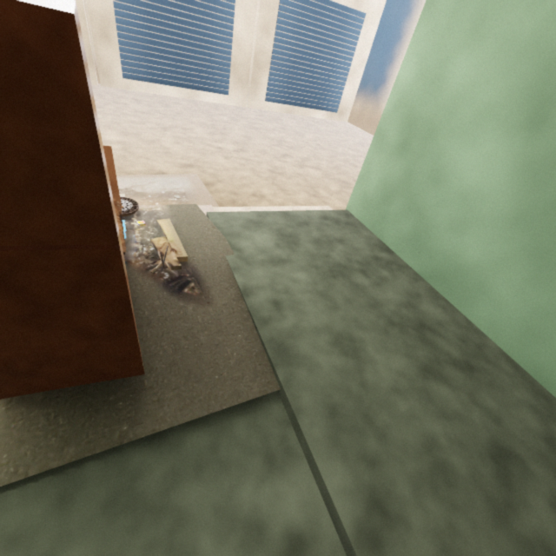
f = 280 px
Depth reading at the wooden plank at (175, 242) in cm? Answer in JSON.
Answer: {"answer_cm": 130}
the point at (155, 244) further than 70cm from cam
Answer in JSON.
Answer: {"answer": true}
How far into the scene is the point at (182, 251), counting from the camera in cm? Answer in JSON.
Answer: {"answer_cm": 126}
